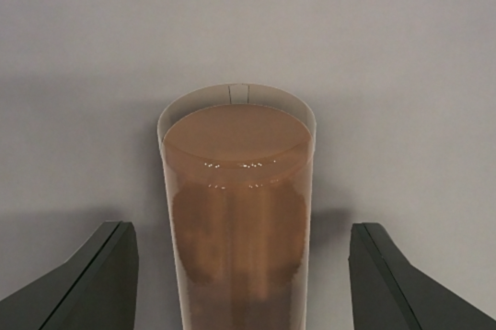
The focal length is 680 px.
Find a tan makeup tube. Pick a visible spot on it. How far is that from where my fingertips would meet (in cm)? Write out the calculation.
Where the fingertips would meet: at (245, 276), depth ≈ 16.9 cm
Tan makeup tube: at (243, 175), depth ≈ 12.7 cm
Forward = object depth - fingertip depth = 12.7 - 16.9 = -4.2 cm
Right of the fingertips ≈ 0.1 cm
Down from the fingertips ≈ -2.2 cm
Distance = √(forward² + right² + down²) = √((-4.2)² + 0.1² + (-2.2)²) = 4.7 cm
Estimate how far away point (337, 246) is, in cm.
18.1
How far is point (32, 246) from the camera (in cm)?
18.1
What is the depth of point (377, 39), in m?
0.143
